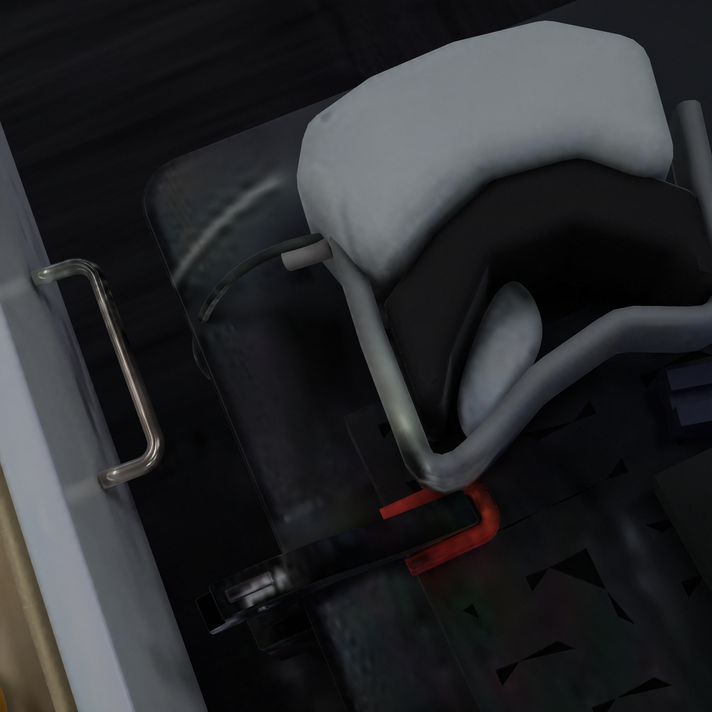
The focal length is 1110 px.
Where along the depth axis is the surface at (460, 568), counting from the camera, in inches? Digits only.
16.4
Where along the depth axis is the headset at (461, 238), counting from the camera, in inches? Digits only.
15.9
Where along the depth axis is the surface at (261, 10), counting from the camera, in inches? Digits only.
57.0
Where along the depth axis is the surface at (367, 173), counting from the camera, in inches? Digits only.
15.8
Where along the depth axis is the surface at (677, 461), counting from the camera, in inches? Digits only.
16.7
